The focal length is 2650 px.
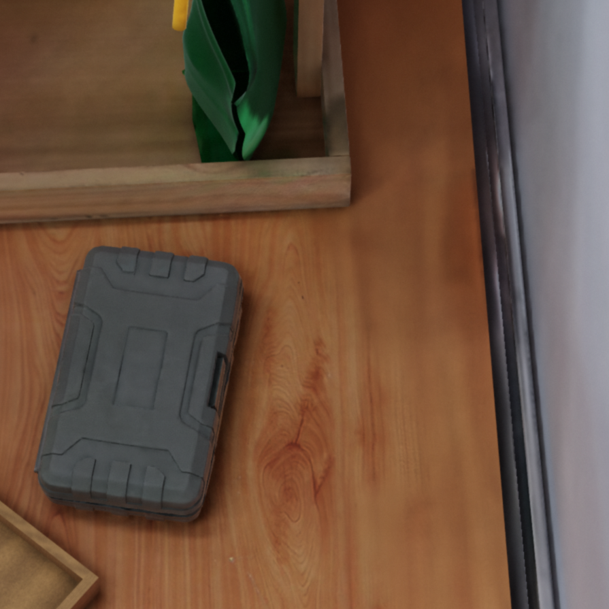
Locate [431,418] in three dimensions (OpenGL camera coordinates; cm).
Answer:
(9.5, -8.5, -197.6)

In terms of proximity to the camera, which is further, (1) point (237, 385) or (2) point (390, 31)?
(2) point (390, 31)

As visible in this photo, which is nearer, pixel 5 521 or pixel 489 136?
pixel 5 521

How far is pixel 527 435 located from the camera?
6.528ft

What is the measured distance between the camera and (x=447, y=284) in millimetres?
2026

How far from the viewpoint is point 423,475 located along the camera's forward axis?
195.5 centimetres

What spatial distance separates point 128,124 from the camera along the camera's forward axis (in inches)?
81.73

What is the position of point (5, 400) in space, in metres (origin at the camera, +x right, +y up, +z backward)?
(-0.223, -0.072, -1.979)

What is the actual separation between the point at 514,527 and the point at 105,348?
1.079ft

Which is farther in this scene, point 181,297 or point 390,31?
point 390,31

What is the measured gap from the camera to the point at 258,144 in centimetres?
204.5

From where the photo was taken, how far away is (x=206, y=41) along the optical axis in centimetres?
178.5

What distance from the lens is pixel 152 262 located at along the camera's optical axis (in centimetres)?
197.5

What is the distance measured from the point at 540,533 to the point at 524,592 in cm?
4.8

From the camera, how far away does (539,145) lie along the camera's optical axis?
6.407 feet

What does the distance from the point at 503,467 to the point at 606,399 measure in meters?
0.320

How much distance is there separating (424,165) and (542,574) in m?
0.344
